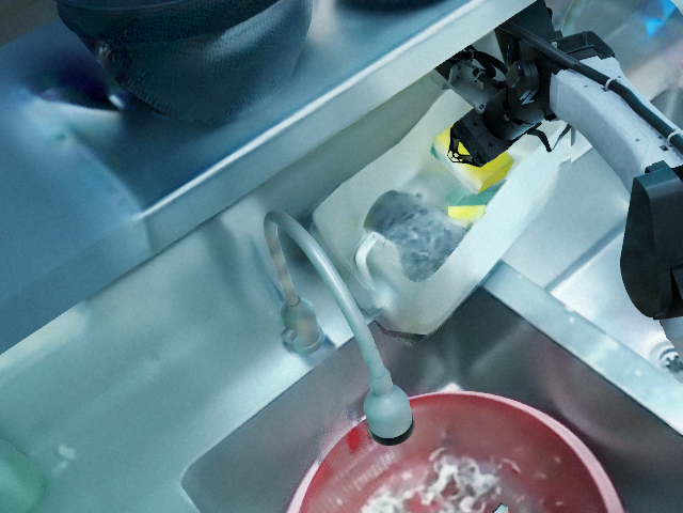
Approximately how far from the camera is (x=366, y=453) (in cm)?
107.3

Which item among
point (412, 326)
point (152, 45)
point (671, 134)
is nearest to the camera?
point (152, 45)

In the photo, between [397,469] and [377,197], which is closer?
[377,197]

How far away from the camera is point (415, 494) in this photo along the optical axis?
111.1cm

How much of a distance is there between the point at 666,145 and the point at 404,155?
419mm

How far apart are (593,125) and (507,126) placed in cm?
19.8

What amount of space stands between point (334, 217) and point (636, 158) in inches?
16.09

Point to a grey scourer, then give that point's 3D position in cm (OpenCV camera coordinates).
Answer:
(396, 208), at (7.0, -6.1, 92.4)

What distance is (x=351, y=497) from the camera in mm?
1069

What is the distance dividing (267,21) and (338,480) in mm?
752

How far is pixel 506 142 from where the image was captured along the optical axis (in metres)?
0.887

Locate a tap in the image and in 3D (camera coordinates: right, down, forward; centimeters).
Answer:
[301,317], at (-4.9, 7.6, 89.4)

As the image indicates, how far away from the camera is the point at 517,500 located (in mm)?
1080

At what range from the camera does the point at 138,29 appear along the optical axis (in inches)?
17.38

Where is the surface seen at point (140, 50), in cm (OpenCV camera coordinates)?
(-12.6, -12.9, 45.3)

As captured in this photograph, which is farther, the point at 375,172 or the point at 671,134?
the point at 375,172

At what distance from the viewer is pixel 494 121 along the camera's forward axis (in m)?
0.864

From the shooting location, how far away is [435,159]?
101.3 centimetres

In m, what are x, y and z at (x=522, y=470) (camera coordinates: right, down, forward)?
(0.270, 0.319, 1.078)
